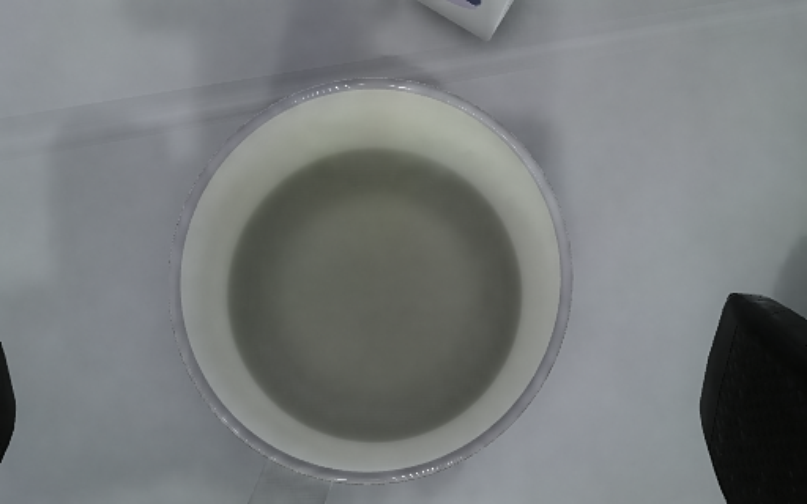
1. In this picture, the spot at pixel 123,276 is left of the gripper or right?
left
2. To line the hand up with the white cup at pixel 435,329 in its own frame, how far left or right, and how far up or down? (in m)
right: 0.017 / down: 0.072
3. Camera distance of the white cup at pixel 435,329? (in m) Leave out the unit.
0.244
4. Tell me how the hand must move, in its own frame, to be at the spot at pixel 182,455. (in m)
left: 0.061 / down: 0.106 / forward: 0.091
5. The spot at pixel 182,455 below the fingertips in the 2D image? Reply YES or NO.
YES
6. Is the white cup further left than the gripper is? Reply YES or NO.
NO
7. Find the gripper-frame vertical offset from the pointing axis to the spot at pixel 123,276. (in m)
down: 0.060
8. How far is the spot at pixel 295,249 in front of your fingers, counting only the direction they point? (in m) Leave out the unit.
0.123
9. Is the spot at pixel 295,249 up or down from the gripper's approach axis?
down
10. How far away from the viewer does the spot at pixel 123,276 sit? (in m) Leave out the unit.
0.248
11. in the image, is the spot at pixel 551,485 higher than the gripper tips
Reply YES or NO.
NO
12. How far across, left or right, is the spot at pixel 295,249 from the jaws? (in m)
left: 0.027
